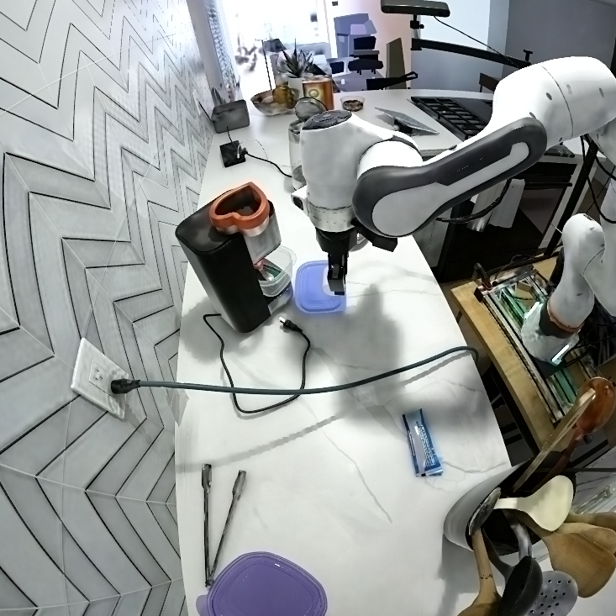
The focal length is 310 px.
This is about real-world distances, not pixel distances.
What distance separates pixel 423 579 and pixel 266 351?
546mm

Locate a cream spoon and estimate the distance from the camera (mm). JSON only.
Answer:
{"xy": [542, 504], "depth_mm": 291}

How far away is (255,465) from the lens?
51.9 cm

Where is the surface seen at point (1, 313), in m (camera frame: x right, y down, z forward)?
(-0.317, 0.005, 0.214)

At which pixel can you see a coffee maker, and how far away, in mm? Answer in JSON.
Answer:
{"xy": [241, 283], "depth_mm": 573}

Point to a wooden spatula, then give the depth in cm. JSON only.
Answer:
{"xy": [571, 417], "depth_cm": 21.8}

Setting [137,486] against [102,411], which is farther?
[137,486]

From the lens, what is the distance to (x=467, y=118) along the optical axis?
4.158ft

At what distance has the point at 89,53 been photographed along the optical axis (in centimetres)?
34.9

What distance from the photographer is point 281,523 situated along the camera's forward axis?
17.78 inches

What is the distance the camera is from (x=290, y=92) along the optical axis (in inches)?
52.89

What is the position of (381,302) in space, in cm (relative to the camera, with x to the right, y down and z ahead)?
(16.7, -1.3, 70.2)

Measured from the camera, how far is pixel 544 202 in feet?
4.44

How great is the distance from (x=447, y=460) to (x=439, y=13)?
997 millimetres

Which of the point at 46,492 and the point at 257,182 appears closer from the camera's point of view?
the point at 46,492

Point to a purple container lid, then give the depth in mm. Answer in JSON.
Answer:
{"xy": [275, 597], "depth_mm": 331}

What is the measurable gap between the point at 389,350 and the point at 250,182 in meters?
0.42

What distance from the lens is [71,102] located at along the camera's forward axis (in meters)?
0.33

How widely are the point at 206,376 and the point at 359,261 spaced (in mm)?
458

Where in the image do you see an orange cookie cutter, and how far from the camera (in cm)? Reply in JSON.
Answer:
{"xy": [242, 226], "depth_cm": 47.4}

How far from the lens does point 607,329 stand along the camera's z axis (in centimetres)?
58.8

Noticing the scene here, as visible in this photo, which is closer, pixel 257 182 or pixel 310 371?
pixel 310 371
